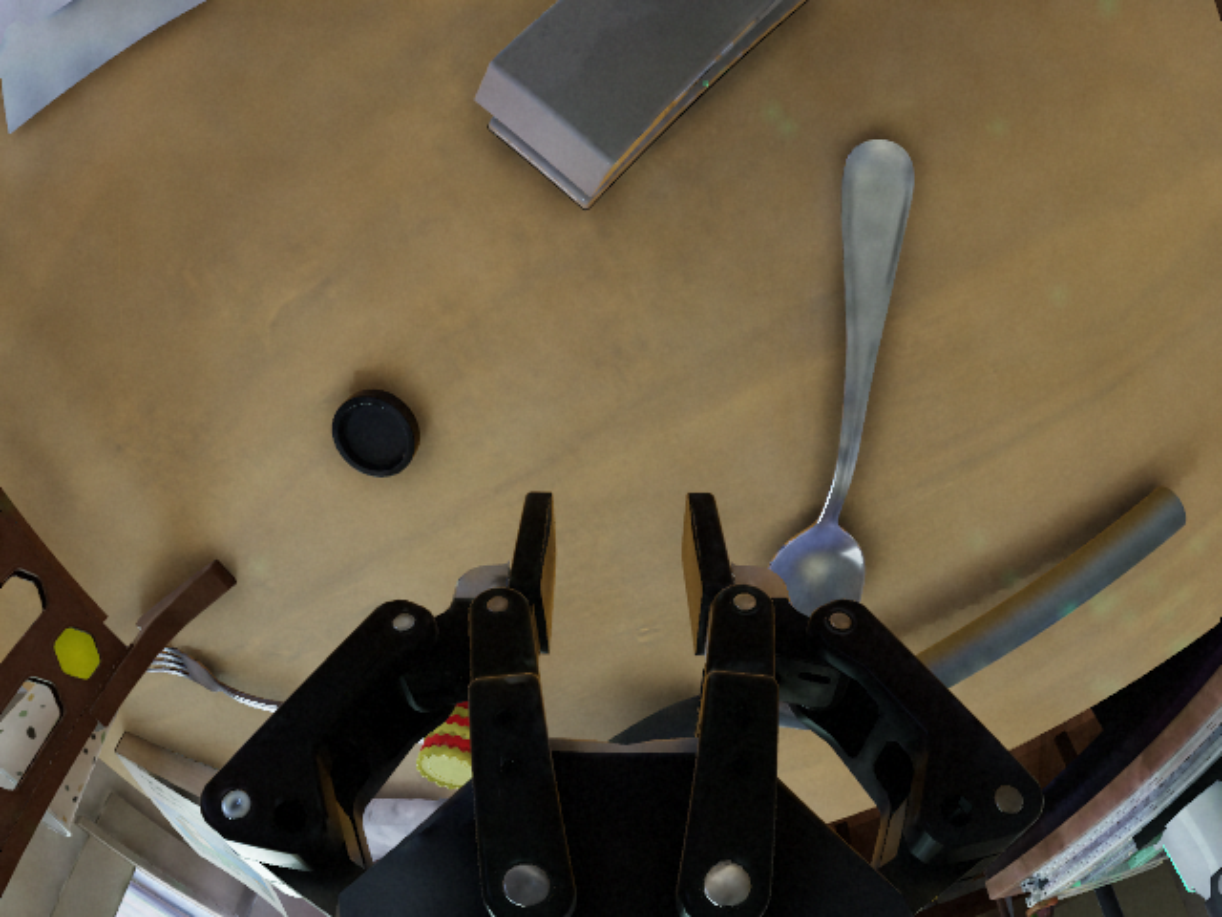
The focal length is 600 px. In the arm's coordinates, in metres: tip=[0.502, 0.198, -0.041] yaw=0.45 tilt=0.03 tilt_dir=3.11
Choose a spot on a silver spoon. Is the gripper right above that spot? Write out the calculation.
Silver spoon: pixel (814, 583)
Where the gripper would land: (621, 439)
Offset right in the picture: about 0.075 m
Offset up in the picture: about -0.059 m
Picture right, in the arm's axes = (cos(yaw), sin(yaw)) = (cos(0.45), sin(0.45)) = (0.900, 0.435)
Picture up, in the arm's axes = (-sin(yaw), cos(yaw)) = (-0.435, 0.900)
Move = offset right * picture right + offset up * picture up = 0.075 * (0.900, 0.435) + (-0.059) * (-0.435, 0.900) = (0.093, -0.020) m
Goal = tip + move = (0.502, 0.198) + (0.093, -0.020) = (0.595, 0.178) m
Distance to move = sqrt(0.093^2 + (-0.020)^2) = 0.095 m
Lined up (within 0.02 m)? 0.095 >= 0.02, so no
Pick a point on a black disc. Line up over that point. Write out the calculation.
Black disc: pixel (367, 446)
Where the gripper would land: (621, 439)
Offset right in the picture: about -0.087 m
Offset up in the picture: about -0.001 m
Picture right, in the arm's axes = (cos(yaw), sin(yaw)) = (cos(0.45), sin(0.45)) = (0.900, 0.435)
Picture up, in the arm's axes = (-sin(yaw), cos(yaw)) = (-0.435, 0.900)
Move = offset right * picture right + offset up * picture up = -0.087 * (0.900, 0.435) + (-0.001) * (-0.435, 0.900) = (-0.078, -0.039) m
Goal = tip + move = (0.502, 0.198) + (-0.078, -0.039) = (0.424, 0.159) m
Distance to move = sqrt((-0.078)^2 + (-0.039)^2) = 0.087 m
Lined up before moving (within 0.02 m)? 0.087 >= 0.02, so no
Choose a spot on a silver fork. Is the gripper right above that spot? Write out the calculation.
Silver fork: pixel (201, 675)
Where the gripper would land: (621, 439)
Offset right in the picture: about -0.237 m
Offset up in the picture: about -0.150 m
Picture right, in the arm's axes = (cos(yaw), sin(yaw)) = (cos(0.45), sin(0.45)) = (0.900, 0.435)
Picture up, in the arm's axes = (-sin(yaw), cos(yaw)) = (-0.435, 0.900)
Move = offset right * picture right + offset up * picture up = -0.237 * (0.900, 0.435) + (-0.150) * (-0.435, 0.900) = (-0.148, -0.238) m
Goal = tip + move = (0.502, 0.198) + (-0.148, -0.238) = (0.354, -0.040) m
Distance to move = sqrt((-0.148)^2 + (-0.238)^2) = 0.280 m
Lined up (within 0.02 m)? 0.280 >= 0.02, so no
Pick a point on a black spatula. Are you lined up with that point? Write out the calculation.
Black spatula: pixel (1119, 547)
Where the gripper would land: (621, 439)
Offset right in the picture: about 0.214 m
Offset up in the picture: about -0.036 m
Picture right, in the arm's axes = (cos(yaw), sin(yaw)) = (cos(0.45), sin(0.45)) = (0.900, 0.435)
Picture up, in the arm's axes = (-sin(yaw), cos(yaw)) = (-0.435, 0.900)
Move = offset right * picture right + offset up * picture up = 0.214 * (0.900, 0.435) + (-0.036) * (-0.435, 0.900) = (0.208, 0.061) m
Goal = tip + move = (0.502, 0.198) + (0.208, 0.061) = (0.710, 0.259) m
Distance to move = sqrt(0.208^2 + 0.061^2) = 0.217 m
Lined up (within 0.02 m)? 0.217 >= 0.02, so no
